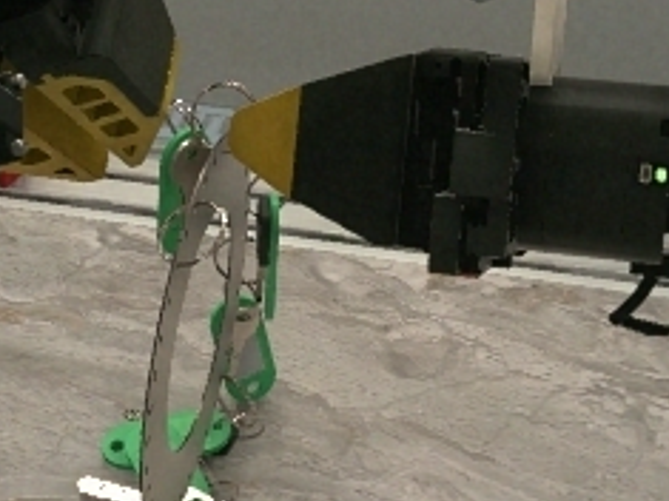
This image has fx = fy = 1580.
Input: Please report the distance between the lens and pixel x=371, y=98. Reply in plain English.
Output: About 19.1 in from the camera.
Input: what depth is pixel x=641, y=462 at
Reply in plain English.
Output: The depth is 25.1 in.
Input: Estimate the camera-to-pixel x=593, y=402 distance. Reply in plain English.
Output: Depth: 26.3 in.
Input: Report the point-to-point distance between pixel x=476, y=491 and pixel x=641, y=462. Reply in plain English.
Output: About 2.8 in.
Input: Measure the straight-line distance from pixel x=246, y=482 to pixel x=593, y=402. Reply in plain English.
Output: I'd say 6.1 in.
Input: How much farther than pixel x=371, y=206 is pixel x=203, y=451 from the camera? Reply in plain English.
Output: 5.0 in, approximately.
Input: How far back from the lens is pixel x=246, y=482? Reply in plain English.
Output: Maybe 24.1 in.
